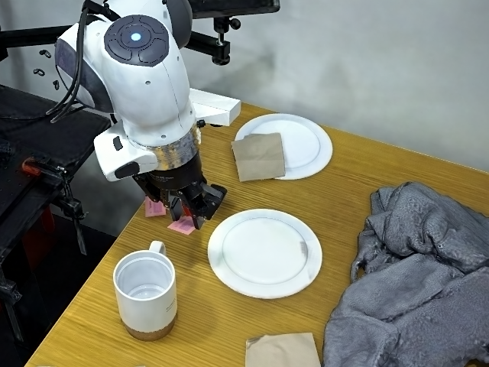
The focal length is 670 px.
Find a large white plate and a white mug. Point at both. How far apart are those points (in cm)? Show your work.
Large white plate: at (257, 264), depth: about 108.8 cm
White mug: at (137, 290), depth: about 102.5 cm
Offset across the image: about 19.3 cm
Depth offset = 108.8 - 102.5 = 6.3 cm
Distance = sqrt(offset across the image^2 + depth offset^2) = sqrt(19.3^2 + 6.3^2) = 20.3 cm
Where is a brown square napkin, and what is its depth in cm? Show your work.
Position in the image: (260, 160)
Edge pixels: (234, 160), (283, 153)
Size in the image = sqrt((283 - 234)^2 + (160 - 153)^2) = 49 px
Actual size: about 9.5 cm
Depth = focal length * actual size / size in the image = 670 * 9.5 / 49 = 129.9 cm
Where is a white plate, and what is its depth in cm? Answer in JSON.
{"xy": [297, 138], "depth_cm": 130.1}
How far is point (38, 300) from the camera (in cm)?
144.7
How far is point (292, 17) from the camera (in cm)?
125.8
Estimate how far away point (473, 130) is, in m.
1.249
